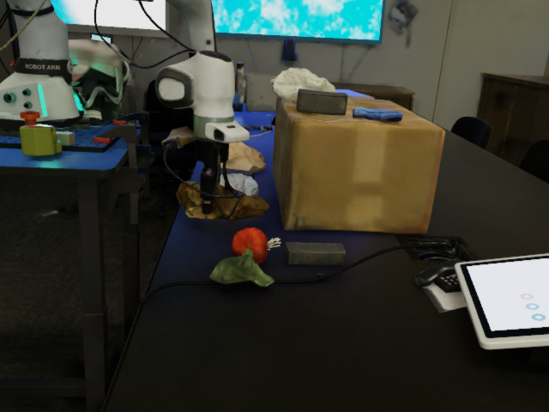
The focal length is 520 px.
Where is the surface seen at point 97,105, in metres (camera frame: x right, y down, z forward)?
(-0.496, -0.282, 1.443)

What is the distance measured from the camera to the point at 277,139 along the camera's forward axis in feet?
5.09

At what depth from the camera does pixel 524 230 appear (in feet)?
4.36

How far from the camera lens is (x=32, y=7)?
3.799 feet

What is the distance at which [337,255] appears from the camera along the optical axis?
1063 millimetres

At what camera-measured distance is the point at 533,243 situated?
4.098 ft

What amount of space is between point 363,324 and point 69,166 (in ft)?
2.21

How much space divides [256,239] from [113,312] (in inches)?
55.43

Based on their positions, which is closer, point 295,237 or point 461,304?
point 461,304

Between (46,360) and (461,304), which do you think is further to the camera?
(46,360)

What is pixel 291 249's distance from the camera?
1063mm

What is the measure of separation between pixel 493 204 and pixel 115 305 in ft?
5.24

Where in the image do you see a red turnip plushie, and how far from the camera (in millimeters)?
(226, 272), 939 millimeters

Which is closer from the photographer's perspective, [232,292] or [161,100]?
[232,292]

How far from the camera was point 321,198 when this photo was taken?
3.998ft

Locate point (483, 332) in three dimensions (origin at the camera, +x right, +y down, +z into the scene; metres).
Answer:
(0.306, 0.186, 0.756)

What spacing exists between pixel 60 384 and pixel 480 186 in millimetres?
1470

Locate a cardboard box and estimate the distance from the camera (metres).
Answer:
[329,165], 1.193 metres

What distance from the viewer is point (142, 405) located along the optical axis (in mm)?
656

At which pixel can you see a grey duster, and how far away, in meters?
(316, 256), 1.060 meters
